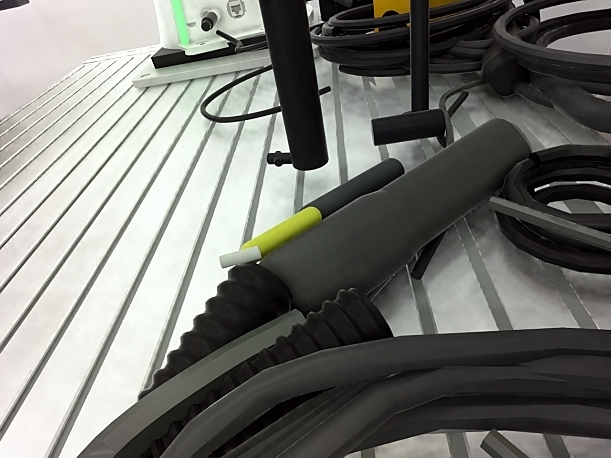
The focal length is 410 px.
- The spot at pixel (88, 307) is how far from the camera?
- 22.0 cm
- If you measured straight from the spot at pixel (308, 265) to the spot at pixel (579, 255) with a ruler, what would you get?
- 10.8 cm
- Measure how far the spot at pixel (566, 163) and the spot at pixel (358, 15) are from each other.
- 35.1 cm
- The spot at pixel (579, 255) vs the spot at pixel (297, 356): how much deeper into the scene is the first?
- 4.7 cm
